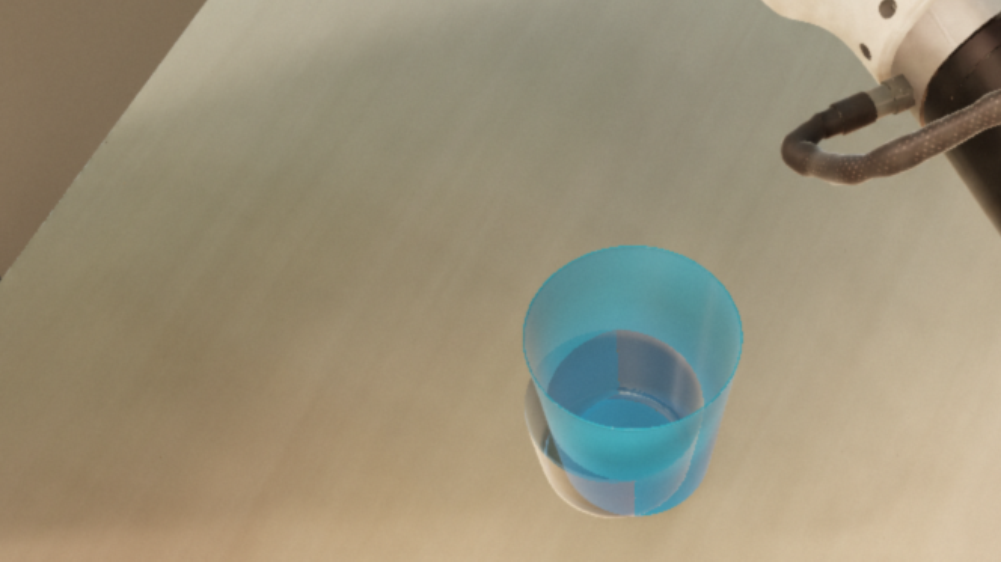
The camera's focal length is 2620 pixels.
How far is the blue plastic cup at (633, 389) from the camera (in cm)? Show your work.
Real size ≈ 10.1 cm
Opposite edges: (633, 245), (633, 516)
Size in pixels = 516 − 245 = 271 px
Distance = focal length × real size ÷ size in pixels = 2620 × 10.1 ÷ 271 = 97.6 cm
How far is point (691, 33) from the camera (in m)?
1.115
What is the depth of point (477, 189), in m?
1.073
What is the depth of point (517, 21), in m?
1.127
